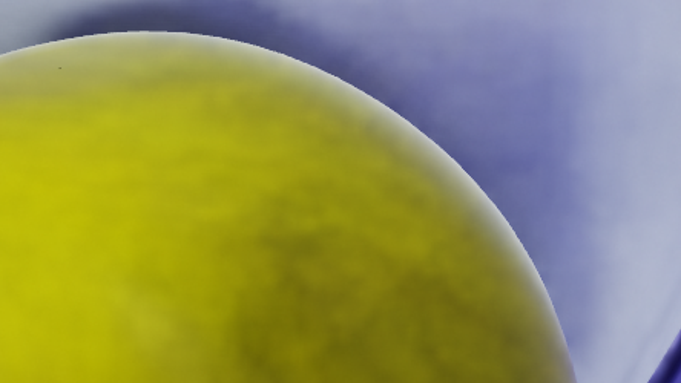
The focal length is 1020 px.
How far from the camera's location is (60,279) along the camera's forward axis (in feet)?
0.221

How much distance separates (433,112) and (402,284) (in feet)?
0.160

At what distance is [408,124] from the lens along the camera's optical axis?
0.284 ft

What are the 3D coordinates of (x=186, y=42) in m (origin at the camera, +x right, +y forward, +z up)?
(-0.012, 0.081, 0.012)

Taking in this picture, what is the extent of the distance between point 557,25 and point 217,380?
68mm

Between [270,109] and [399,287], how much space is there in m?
0.016

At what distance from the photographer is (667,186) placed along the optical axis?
13.5 cm

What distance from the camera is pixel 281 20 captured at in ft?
0.350

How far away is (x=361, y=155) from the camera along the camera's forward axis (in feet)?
0.247

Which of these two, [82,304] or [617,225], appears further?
[617,225]

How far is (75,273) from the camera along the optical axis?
0.067 m

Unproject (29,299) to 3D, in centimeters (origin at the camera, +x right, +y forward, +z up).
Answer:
(-2.0, 6.8, -0.7)

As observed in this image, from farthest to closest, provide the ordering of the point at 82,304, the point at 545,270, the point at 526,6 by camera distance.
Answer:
the point at 545,270
the point at 526,6
the point at 82,304

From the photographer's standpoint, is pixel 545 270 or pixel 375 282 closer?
pixel 375 282

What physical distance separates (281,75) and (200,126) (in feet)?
0.034

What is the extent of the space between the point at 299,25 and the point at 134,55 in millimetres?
33

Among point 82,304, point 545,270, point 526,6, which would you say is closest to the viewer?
point 82,304

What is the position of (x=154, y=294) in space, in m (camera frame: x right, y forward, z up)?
(-0.012, 0.067, -0.007)

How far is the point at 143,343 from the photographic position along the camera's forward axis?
0.067m

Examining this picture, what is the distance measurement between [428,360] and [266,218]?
0.051 ft

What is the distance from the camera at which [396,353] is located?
7.1cm

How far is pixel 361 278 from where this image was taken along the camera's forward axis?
0.070m

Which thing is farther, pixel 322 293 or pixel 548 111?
pixel 548 111
